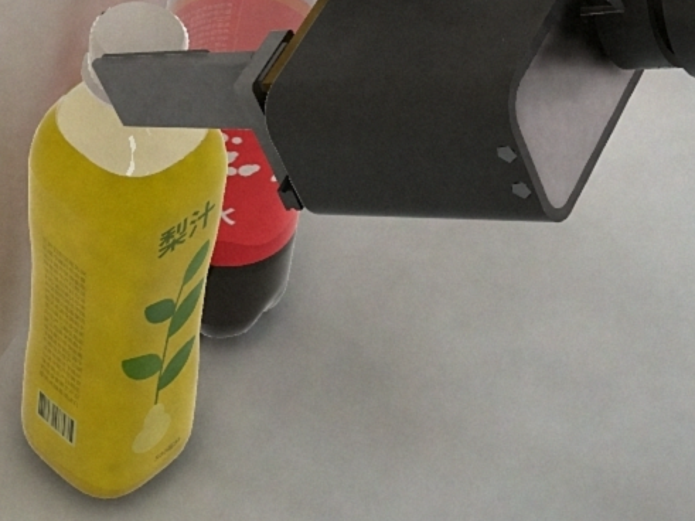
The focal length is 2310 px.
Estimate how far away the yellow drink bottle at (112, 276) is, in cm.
77.9
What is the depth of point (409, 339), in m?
0.917
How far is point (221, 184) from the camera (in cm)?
74.9
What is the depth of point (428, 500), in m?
0.871
